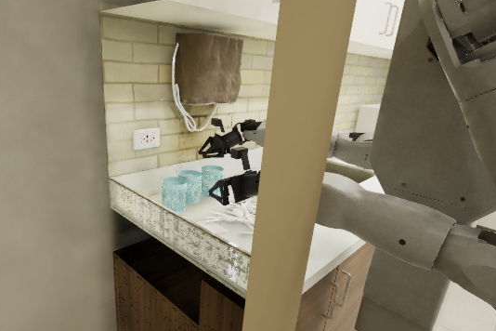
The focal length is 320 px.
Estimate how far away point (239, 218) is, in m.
1.101
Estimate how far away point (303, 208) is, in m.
0.519
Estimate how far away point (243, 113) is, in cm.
155.3
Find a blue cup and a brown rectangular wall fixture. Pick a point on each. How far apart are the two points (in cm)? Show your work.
Blue cup: at (190, 200), depth ≈ 124.7 cm
Brown rectangular wall fixture: at (202, 79), depth ≈ 114.3 cm
Difference in the image plane ≈ 44.1 cm
Depth difference = 124.7 − 114.3 = 10.4 cm
Distance = √(difference in the image plane² + depth difference²) = √(44.1² + 10.4²) = 45.3 cm
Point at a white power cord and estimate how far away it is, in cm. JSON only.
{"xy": [175, 92], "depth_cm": 120.2}
